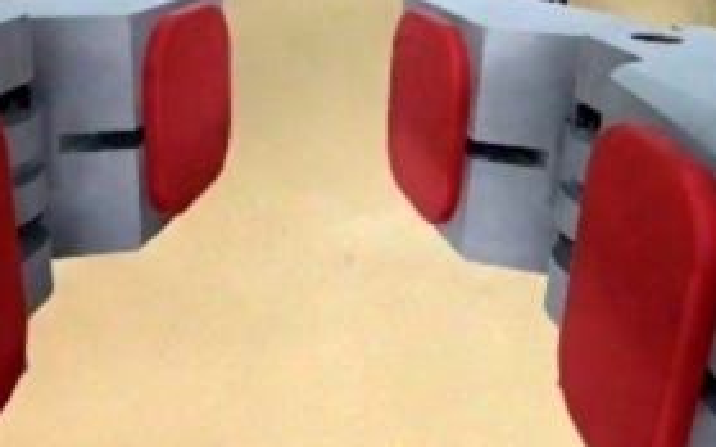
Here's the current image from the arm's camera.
Between pixel (x=50, y=34) and pixel (x=365, y=291), the one lying at greater depth is pixel (x=365, y=291).
Comparing pixel (x=134, y=116) and pixel (x=399, y=417), the more distant object is pixel (x=399, y=417).
The depth of pixel (x=216, y=214) is 23.3 centimetres.
Seen from the camera, pixel (x=180, y=42) lies at a depth of 10.7 centimetres.
Pixel (x=83, y=271) appears at a camera distance of 24.2 centimetres.
The actual distance between pixel (x=83, y=271) and pixel (x=365, y=291) is close to 9.1 centimetres.
The segment joining pixel (x=50, y=34) and pixel (x=216, y=214) has a length of 14.2 centimetres.
